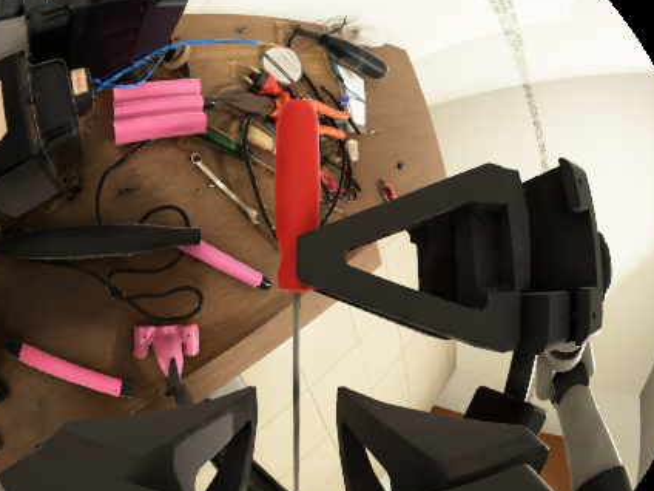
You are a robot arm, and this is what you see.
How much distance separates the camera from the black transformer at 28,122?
9.0 cm

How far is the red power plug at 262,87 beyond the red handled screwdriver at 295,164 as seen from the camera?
24.7 cm

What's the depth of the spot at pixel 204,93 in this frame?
29.6 cm

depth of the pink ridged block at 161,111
24.2 cm

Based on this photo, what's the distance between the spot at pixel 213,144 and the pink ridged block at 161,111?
7.6 cm

